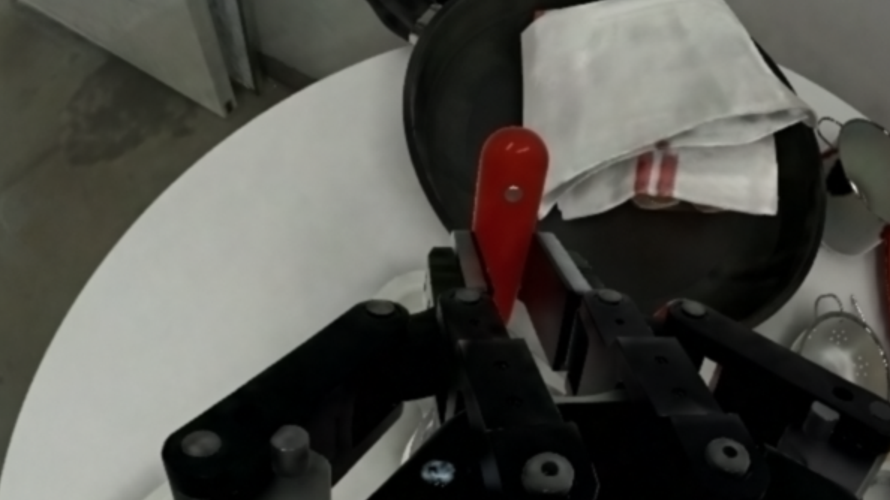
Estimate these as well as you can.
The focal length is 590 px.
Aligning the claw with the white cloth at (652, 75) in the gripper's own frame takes 13.9 centimetres to the right and 3.3 centimetres up.
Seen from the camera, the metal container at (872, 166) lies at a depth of 37.9 centimetres.
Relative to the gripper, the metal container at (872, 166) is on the right.
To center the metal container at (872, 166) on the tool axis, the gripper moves 37.7 centimetres to the right and 2.9 centimetres down.
